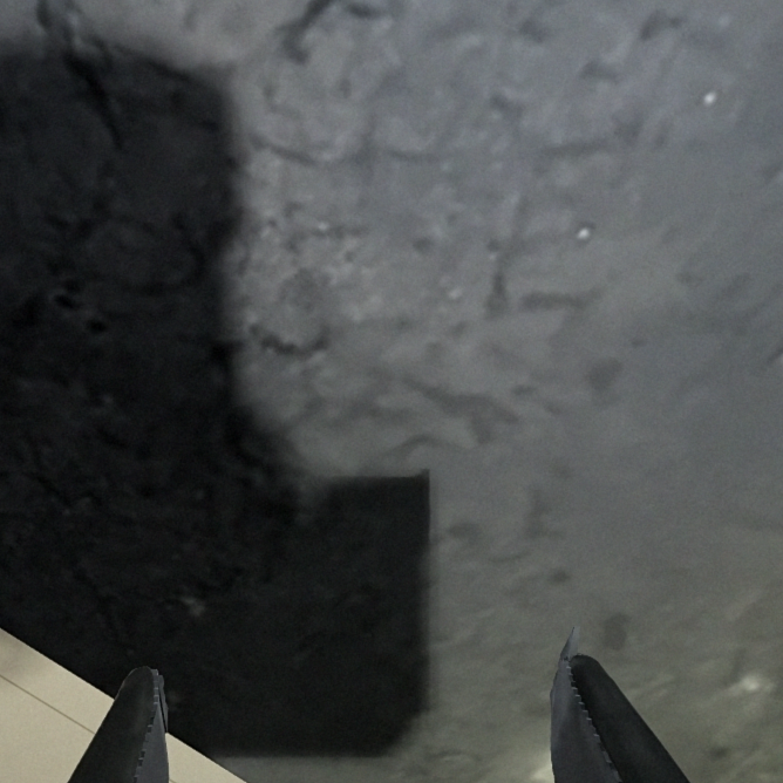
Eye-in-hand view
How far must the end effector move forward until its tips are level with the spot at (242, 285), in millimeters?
Approx. 58 mm
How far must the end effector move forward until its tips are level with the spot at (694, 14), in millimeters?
Approx. 66 mm
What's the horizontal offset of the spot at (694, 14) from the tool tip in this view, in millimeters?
50 mm to the right
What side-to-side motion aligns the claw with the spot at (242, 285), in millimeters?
19 mm to the left
